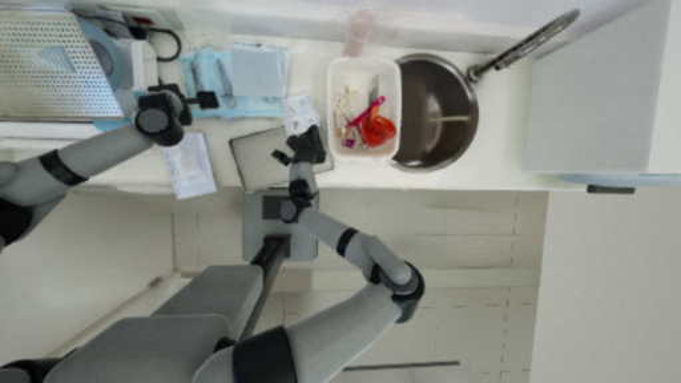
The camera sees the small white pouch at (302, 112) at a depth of 67.5 cm.
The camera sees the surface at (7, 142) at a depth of 60.7 cm.
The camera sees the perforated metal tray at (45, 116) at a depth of 56.7 cm.
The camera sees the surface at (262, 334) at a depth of 28.4 cm.
